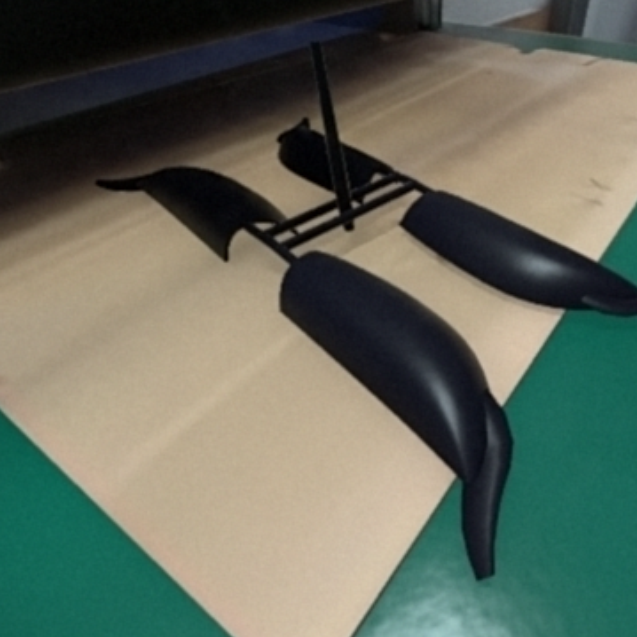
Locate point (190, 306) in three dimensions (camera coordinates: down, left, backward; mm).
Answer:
(-4, 43, -172)

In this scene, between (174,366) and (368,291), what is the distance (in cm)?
6.7

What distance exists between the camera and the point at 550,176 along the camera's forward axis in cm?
19.8

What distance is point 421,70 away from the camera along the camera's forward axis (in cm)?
36.1

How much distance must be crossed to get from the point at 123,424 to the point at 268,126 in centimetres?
22.7

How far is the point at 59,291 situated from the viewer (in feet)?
0.635

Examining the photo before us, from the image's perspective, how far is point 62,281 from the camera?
0.652 ft

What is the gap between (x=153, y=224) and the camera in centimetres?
22.2

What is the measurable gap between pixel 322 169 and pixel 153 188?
0.267 feet

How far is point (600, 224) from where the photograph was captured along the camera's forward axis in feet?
0.528

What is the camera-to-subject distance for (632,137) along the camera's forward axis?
0.709ft

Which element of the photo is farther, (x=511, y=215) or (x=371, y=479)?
(x=511, y=215)

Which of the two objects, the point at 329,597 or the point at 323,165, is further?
the point at 323,165

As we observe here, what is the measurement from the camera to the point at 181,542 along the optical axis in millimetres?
108

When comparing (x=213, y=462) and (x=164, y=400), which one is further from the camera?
(x=164, y=400)

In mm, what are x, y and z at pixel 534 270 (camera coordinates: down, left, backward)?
(-17, -76, -130)

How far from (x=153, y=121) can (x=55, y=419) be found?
24.9 cm
